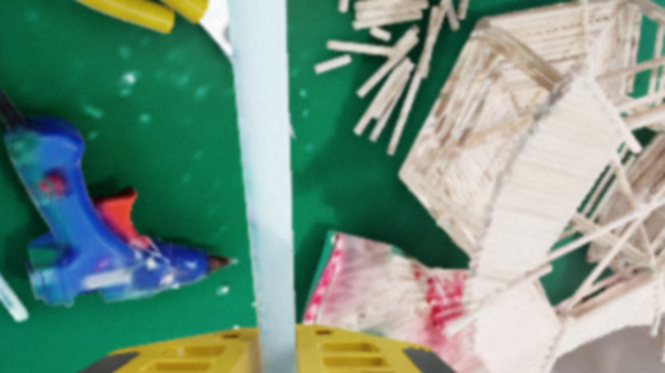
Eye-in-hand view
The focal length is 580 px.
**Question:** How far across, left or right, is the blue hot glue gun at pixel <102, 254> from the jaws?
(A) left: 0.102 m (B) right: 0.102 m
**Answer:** A

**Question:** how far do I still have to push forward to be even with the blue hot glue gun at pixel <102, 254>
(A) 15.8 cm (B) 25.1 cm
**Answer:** A

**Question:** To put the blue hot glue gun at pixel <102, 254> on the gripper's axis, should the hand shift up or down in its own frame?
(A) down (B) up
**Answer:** A

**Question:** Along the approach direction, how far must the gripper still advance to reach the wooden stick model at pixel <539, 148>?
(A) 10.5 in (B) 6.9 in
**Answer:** B

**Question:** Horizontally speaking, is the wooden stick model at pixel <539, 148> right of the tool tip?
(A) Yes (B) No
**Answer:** A

